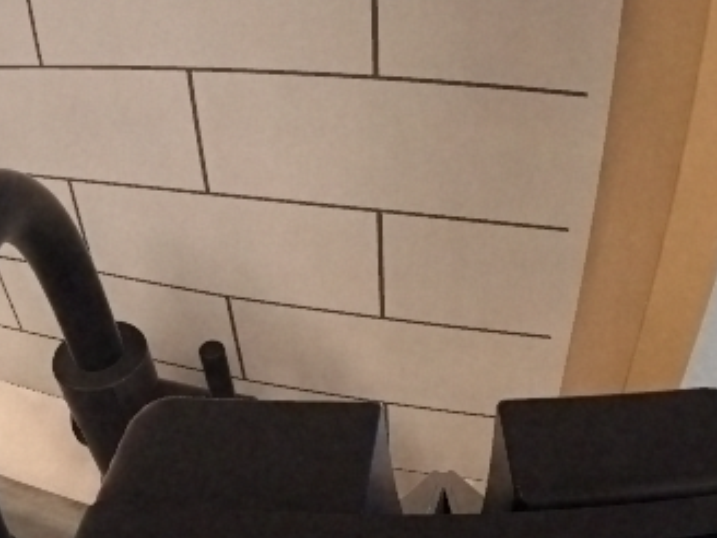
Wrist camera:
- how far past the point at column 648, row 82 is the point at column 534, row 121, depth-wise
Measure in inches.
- 2.2 inches
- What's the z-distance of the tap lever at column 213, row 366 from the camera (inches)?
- 7.5 inches
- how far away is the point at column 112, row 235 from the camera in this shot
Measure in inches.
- 8.4 inches
